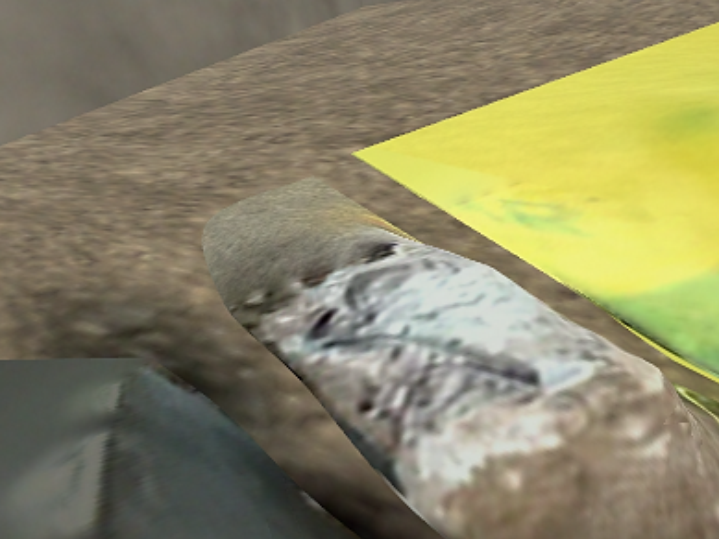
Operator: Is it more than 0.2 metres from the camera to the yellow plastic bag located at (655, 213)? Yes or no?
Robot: Yes.
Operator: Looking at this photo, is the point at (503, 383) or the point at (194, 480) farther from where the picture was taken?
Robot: The point at (194, 480).
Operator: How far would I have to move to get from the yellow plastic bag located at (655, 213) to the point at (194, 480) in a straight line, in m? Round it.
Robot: 0.43 metres.
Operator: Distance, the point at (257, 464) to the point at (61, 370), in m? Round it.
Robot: 0.29 metres.
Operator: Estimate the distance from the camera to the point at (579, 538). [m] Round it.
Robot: 0.24 metres.
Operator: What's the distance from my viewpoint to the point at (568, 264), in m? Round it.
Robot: 0.40 metres.
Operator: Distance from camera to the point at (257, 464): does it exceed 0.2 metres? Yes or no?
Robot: Yes.
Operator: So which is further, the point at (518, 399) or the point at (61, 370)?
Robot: The point at (61, 370).
